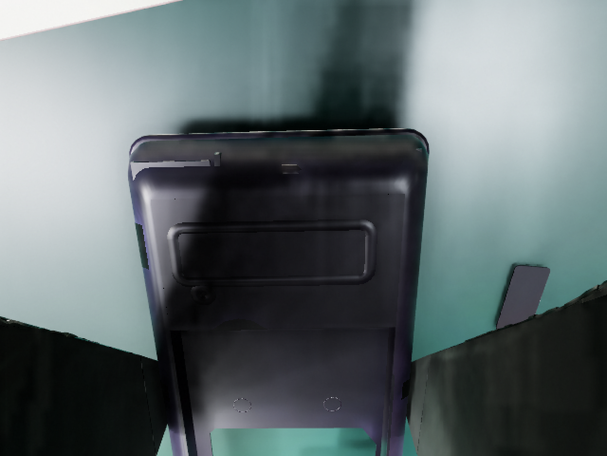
range the surface at (50, 67) to the black plastic housing at (298, 251): 6.0 centimeters
depth to the surface at (50, 67): 8.5 centimeters
the black plastic housing at (298, 251) camera depth: 7.9 centimeters
the surface at (98, 28) depth (from camera): 8.2 centimeters
the surface at (371, 199) range from camera: 7.6 centimeters
